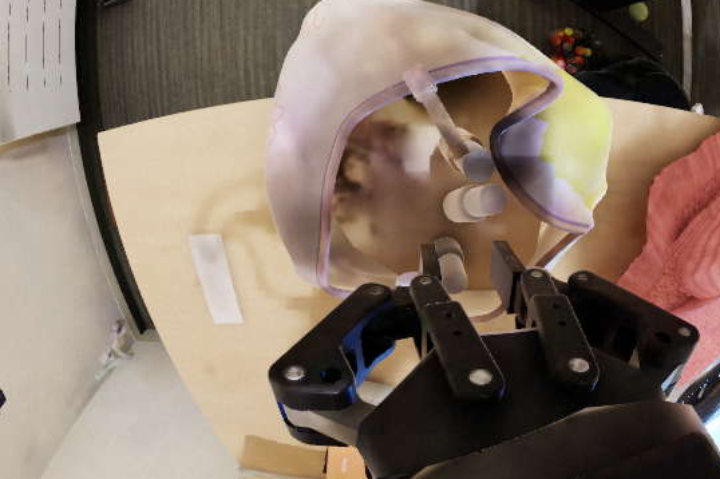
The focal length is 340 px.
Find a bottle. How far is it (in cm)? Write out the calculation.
Position in the image: (470, 210)
Edges: (469, 184), (480, 219)
Size in pixels = √((480 - 469)² + (219 - 184)²) = 37 px
Actual size ≈ 2.0 cm
Distance = focal length · actual size / size in pixels = 340 · 2.0 / 37 = 18.4 cm
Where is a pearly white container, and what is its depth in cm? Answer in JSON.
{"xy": [360, 75], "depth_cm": 12.4}
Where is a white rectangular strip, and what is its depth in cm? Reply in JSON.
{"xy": [214, 295], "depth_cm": 28.1}
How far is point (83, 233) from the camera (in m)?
0.898
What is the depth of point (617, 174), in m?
0.252
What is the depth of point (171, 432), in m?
0.741
